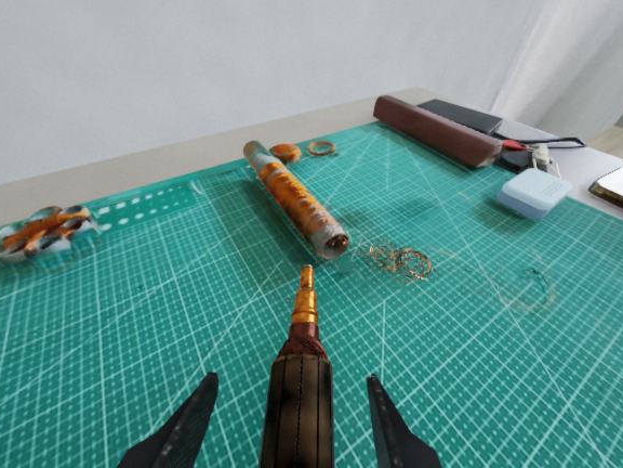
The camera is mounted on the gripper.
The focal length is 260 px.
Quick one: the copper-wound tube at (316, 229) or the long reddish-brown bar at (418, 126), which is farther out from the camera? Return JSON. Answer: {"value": "long reddish-brown bar"}
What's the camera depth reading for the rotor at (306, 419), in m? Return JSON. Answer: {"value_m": 0.106}
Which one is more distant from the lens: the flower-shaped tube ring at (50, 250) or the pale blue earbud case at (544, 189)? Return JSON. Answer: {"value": "pale blue earbud case"}
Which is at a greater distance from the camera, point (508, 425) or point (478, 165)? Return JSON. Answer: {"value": "point (478, 165)"}
